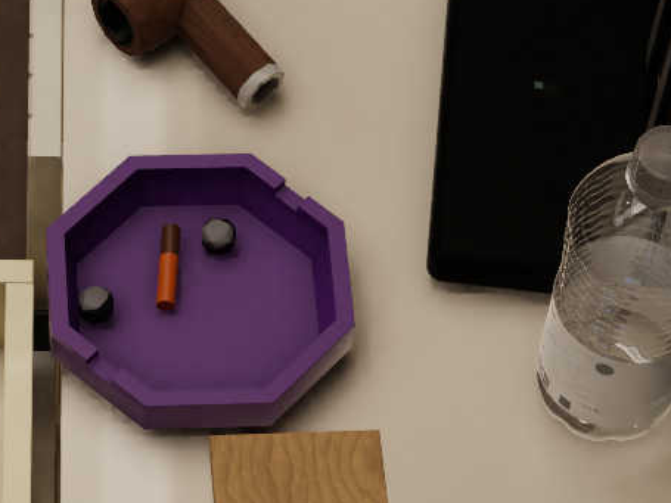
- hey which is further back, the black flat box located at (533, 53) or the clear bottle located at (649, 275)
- The black flat box
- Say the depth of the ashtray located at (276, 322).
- 151 centimeters
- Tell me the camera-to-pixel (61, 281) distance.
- 149 centimeters
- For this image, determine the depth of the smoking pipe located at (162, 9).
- 158 centimeters
